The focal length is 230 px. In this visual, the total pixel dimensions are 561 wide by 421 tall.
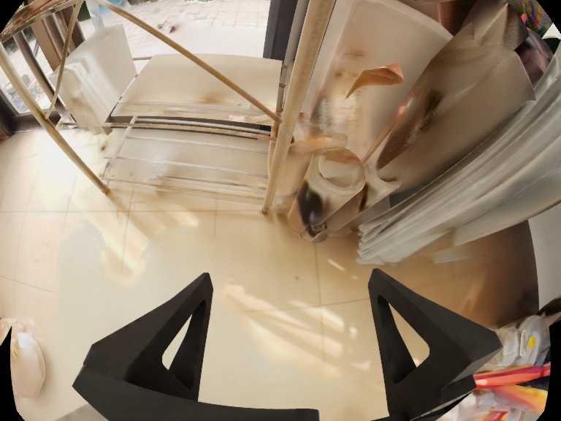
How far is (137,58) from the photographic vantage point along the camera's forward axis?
46.2cm

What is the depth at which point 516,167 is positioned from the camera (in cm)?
19.3

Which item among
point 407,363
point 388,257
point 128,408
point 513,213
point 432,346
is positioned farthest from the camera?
point 388,257

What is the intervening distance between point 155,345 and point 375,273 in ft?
0.349

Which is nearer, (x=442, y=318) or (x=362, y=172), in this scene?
(x=442, y=318)

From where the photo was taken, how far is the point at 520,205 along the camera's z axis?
0.995 ft

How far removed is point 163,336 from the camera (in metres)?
0.064

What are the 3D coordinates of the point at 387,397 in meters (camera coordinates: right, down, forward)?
(0.053, 0.092, 0.077)

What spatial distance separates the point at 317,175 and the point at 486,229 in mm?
460

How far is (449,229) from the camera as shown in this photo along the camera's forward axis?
0.456 meters

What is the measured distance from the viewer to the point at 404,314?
79 millimetres

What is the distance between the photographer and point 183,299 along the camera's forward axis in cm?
8.5

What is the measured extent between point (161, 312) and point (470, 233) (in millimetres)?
640

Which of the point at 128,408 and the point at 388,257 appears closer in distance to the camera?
the point at 128,408

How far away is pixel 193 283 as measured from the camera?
3.95 inches

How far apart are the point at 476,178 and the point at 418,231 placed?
185mm

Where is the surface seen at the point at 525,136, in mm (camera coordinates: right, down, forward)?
(332, -100, 167)
